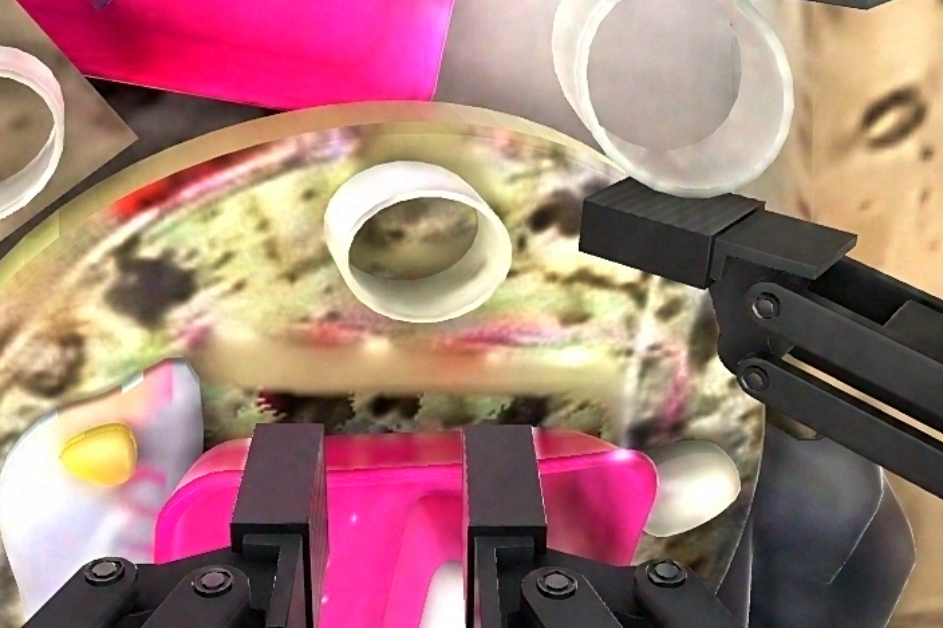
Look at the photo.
### From the jaws, how far left or right is the ring located at [421, 297]? Reply in plain English.
3 millimetres to the right, roughly.

### Is the spot at [40, 111] left or right of the robot hand? Reply in plain English.
The answer is left.

### The ring located at [421, 297]: how far in front of the fingers, along the direction the hand points? Reply in plain English.
103 millimetres or so.

